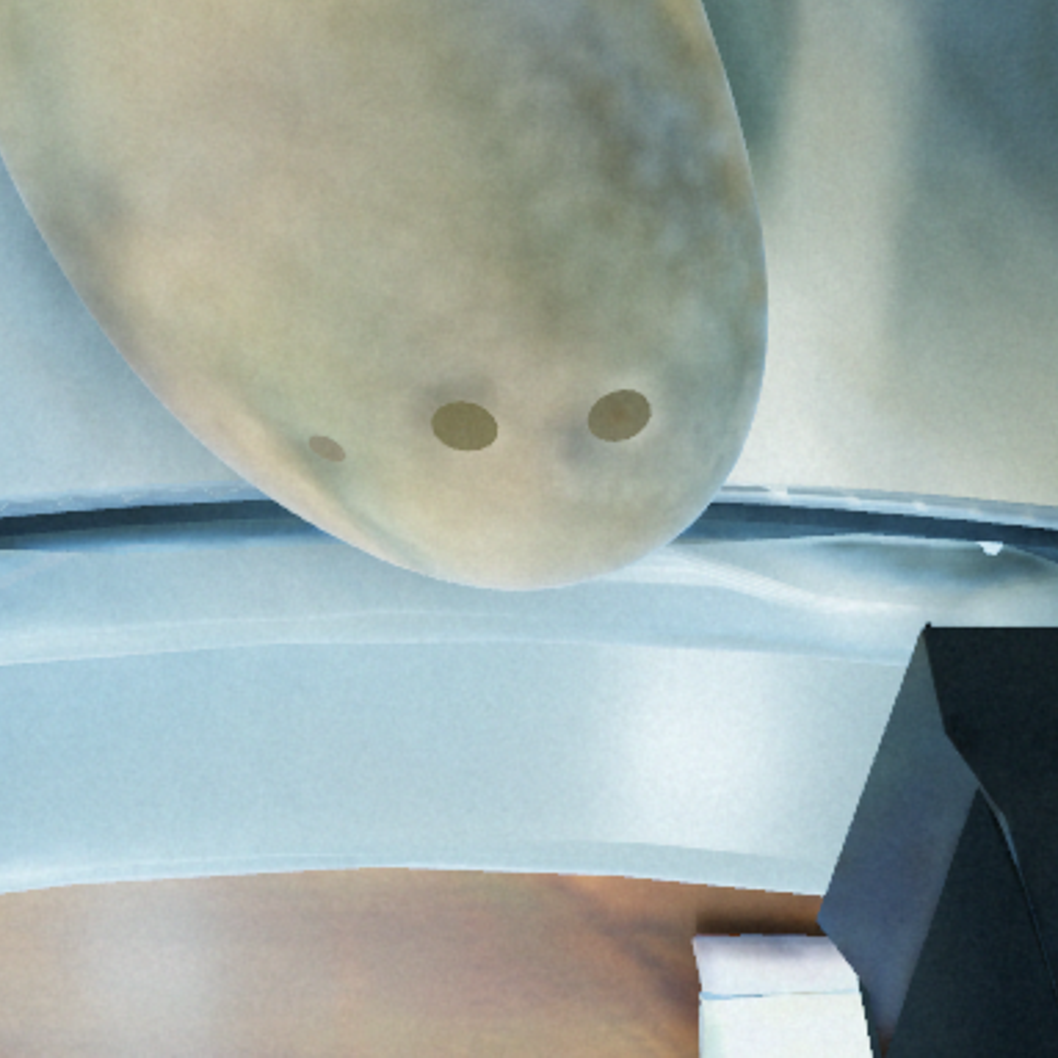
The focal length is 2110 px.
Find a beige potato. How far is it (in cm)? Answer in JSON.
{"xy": [352, 175], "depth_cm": 11.0}
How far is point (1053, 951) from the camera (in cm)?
8.6
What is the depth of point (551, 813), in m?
0.174
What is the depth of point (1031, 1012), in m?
0.087
